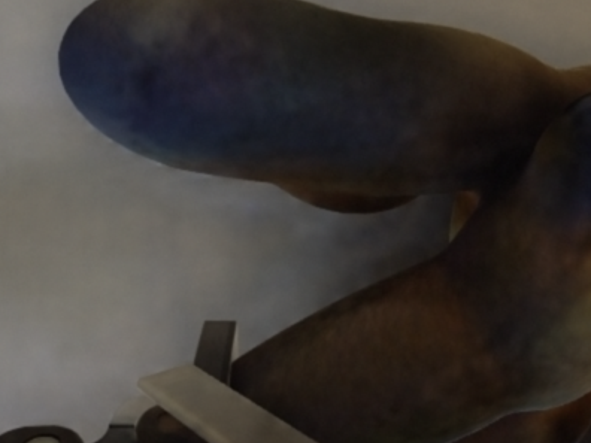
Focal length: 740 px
Is the spot at (296, 69) less than 0.07 m away from where the picture was taken?
No.
Is the spot at (335, 384) less than 0.2 m away from where the picture was taken?
Yes.
Is the spot at (61, 273) less than 0.1 m away from where the picture was taken?
No.
Is the spot at (148, 103) less than 0.22 m away from where the picture was taken?
Yes.
Is the spot at (521, 415) less than 0.31 m away from where the picture was taken?
Yes.
Is the spot at (11, 84) less than 0.3 m away from where the picture was taken?
Yes.
Give me the direct distance from the spot at (335, 384) to the spot at (61, 273). Tell me briefly.
The real-world distance between the spot at (335, 384) and the spot at (61, 273) is approximately 0.072 m.
What's the depth to the spot at (546, 208)? Tell me briefly.
Measured from the camera, the spot at (546, 208) is 0.118 m away.
